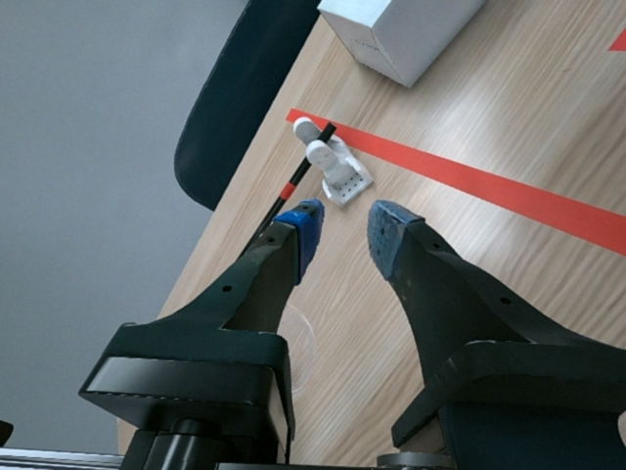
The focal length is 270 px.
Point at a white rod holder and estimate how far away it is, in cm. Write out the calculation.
Position in the image: (336, 182)
Endpoints: (294, 122), (357, 194)
Span in the image = sqrt((357 - 294)**2 + (194 - 122)**2) = 96 px
Real span ~ 10.0 cm
Depth = focal length * real span / span in the image = 270 * 10.0 / 96 = 28.1 cm
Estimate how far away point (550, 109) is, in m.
0.187
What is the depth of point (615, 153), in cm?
15.9
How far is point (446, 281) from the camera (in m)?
0.070
